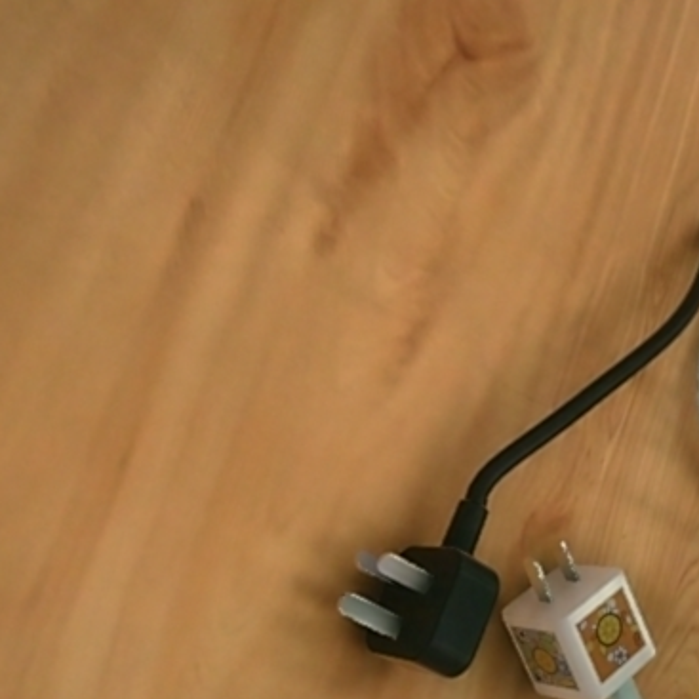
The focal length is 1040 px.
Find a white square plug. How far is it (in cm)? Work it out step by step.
Location: (576, 650)
Edges: (516, 647), (632, 594)
Apparent size = sqrt((632 - 516)^2 + (647 - 594)^2) = 128 px
Real size ≈ 4.1 cm
Depth = focal length * real size / apparent size = 1040 * 4.1 / 128 = 33.3 cm
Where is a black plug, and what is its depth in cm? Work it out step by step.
Location: (446, 606)
Edges: (360, 550), (496, 601)
Apparent size = sqrt((496 - 360)^2 + (601 - 550)^2) = 145 px
Real size ≈ 4.2 cm
Depth = focal length * real size / apparent size = 1040 * 4.2 / 145 = 30.1 cm
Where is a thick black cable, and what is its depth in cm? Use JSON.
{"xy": [591, 395], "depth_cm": 32.5}
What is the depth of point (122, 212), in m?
0.274
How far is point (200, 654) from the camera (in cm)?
28.3
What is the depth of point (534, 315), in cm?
35.3
